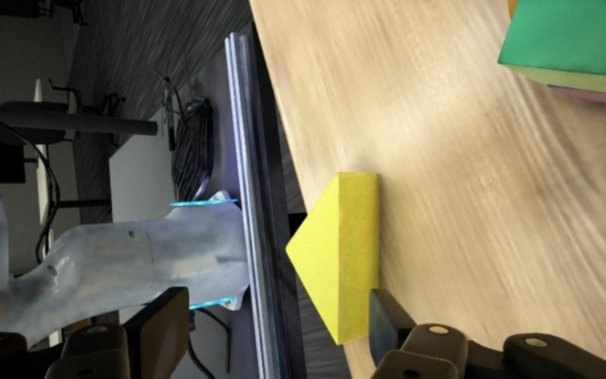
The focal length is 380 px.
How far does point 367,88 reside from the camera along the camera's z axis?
0.252 metres

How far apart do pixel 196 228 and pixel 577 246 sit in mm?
443

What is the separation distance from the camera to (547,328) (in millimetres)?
173

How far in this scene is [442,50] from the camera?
8.27 inches

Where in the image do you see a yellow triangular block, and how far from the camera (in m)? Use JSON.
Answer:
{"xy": [334, 275], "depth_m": 0.225}

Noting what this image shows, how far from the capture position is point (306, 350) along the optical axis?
1861 millimetres

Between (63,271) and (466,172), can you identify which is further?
(63,271)

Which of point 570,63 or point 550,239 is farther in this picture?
point 550,239

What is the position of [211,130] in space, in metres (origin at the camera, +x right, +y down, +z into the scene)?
(-0.154, -0.099, 0.635)

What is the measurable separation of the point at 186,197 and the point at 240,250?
210 mm

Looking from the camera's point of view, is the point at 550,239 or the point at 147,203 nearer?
the point at 550,239

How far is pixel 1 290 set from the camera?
389 mm

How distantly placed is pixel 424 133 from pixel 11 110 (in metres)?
0.800

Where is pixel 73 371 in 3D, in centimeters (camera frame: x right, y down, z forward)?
(-3.5, 2.8, 5.8)

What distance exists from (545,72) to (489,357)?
8.3cm

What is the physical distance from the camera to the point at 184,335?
12.4cm

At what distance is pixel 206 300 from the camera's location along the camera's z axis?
1.750 feet

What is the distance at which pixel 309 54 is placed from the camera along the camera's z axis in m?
0.297
